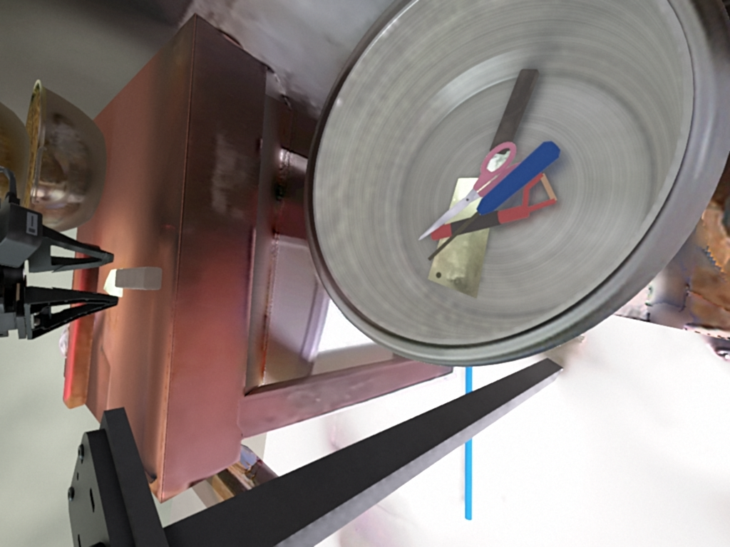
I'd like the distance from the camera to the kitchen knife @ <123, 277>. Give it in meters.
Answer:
0.473
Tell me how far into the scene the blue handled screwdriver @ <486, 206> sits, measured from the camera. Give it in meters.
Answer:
0.470
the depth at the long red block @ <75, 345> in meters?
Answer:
0.612
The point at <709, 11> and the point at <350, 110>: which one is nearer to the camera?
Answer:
point at <709, 11>
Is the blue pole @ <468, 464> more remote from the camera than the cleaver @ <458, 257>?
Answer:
Yes.
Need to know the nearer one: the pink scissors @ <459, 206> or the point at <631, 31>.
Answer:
point at <631, 31>
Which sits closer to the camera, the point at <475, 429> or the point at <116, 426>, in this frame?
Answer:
point at <116, 426>
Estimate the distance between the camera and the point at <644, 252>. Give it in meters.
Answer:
0.243
